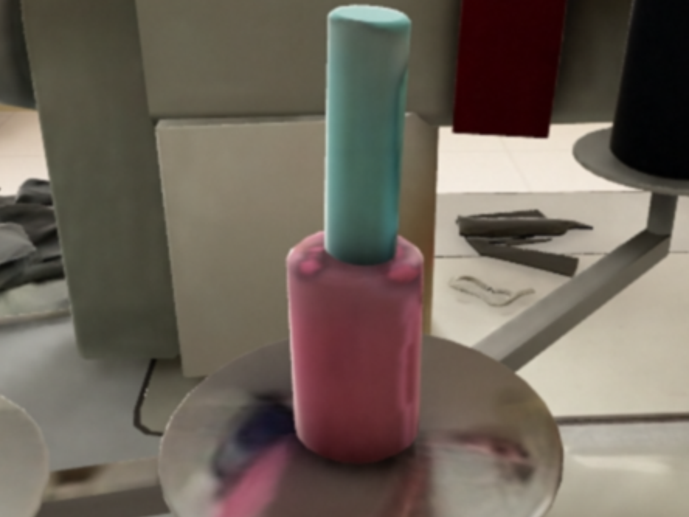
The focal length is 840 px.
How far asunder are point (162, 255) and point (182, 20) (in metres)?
0.123

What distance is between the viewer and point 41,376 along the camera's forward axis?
1.583ft

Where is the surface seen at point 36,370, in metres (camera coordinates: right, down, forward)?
(-0.171, 0.062, 0.488)

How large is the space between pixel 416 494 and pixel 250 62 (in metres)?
0.242

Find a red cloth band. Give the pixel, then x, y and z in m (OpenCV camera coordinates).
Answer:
(494, 13), at (0.069, -0.113, 0.382)

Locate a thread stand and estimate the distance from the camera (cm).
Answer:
(245,447), 25.4 cm

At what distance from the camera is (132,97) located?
41.7 cm

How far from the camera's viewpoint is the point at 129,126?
423 mm

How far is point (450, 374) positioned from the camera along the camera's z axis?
283 millimetres

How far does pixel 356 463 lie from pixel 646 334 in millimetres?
314

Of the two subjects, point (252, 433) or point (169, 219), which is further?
point (169, 219)

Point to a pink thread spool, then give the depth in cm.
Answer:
(363, 370), 22.7 cm

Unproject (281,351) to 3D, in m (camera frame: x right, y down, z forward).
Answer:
(-0.022, 0.032, 0.299)

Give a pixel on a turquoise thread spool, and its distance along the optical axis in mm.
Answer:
(360, 204), 214 mm

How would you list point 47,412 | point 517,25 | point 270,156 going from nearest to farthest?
point 517,25
point 270,156
point 47,412

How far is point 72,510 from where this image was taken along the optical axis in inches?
9.58

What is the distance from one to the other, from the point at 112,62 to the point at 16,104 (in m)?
0.071

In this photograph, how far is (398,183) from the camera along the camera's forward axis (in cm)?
21.6

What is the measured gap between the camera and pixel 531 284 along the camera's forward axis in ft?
1.839

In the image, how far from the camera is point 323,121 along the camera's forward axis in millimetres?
411

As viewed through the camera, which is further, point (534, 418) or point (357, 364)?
point (534, 418)
